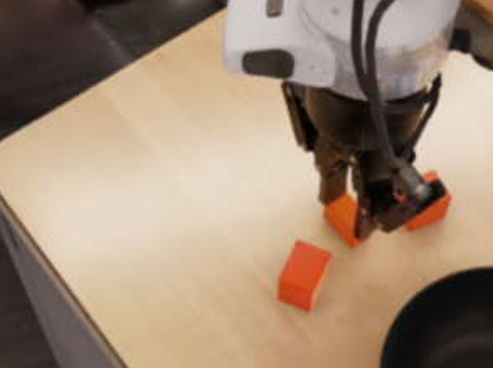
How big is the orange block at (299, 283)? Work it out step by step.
Physical size ≈ 4.8 cm
Endpoints: (291, 305), (314, 247)
Size in pixels = √((314 − 291)² + (305 − 247)²) = 62 px
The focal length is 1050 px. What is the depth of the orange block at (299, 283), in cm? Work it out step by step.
Distance = focal length × physical size / size in pixels = 1050 × 4.8 / 62 = 81.3 cm
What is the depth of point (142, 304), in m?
0.801
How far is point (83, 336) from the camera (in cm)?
88.5
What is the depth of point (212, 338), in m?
0.785
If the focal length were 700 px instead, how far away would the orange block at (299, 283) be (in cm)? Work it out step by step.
Distance = focal length × physical size / size in pixels = 700 × 4.8 / 62 = 54.2 cm
